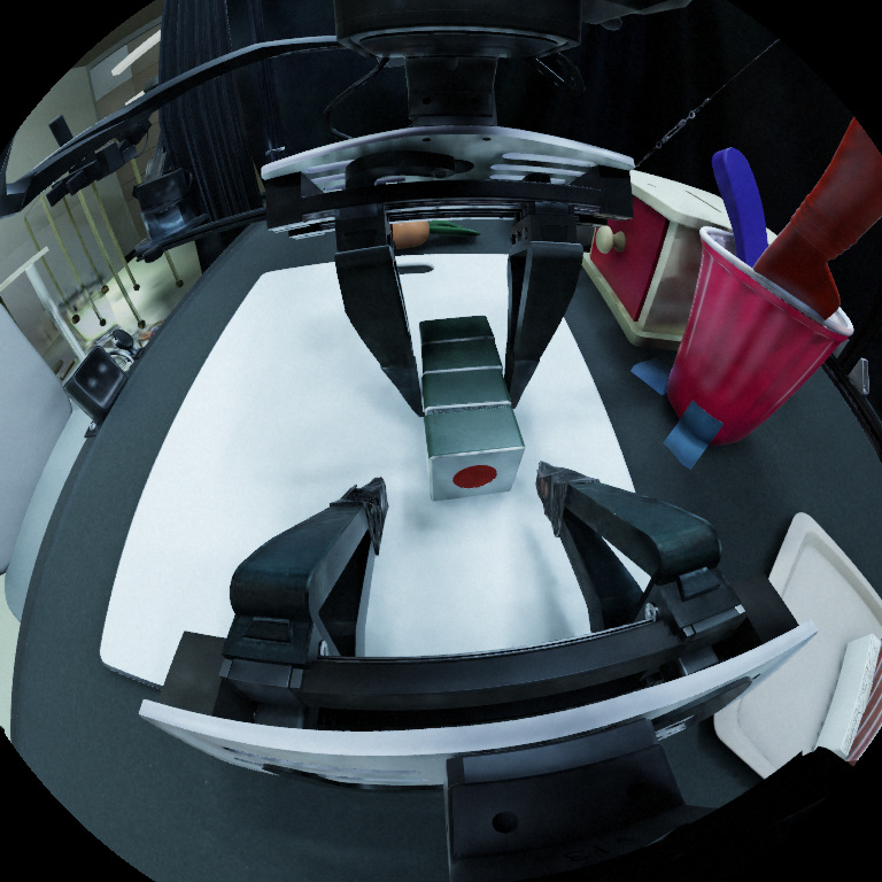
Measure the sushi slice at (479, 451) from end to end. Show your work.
True size: about 3.8 cm
Endpoints: (426, 458), (524, 446)
Apparent size = sqrt((524 - 426)^2 + (458 - 446)^2) = 99 px
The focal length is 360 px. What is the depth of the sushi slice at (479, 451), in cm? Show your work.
Distance from the camera = focal length * true size / apparent size = 360 * 3.8 / 99 = 13.8 cm
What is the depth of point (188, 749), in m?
0.091
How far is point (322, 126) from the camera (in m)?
0.486
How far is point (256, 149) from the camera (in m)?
0.509
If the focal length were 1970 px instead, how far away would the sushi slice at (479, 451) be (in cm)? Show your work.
Distance from the camera = focal length * true size / apparent size = 1970 * 3.8 / 99 = 75.6 cm
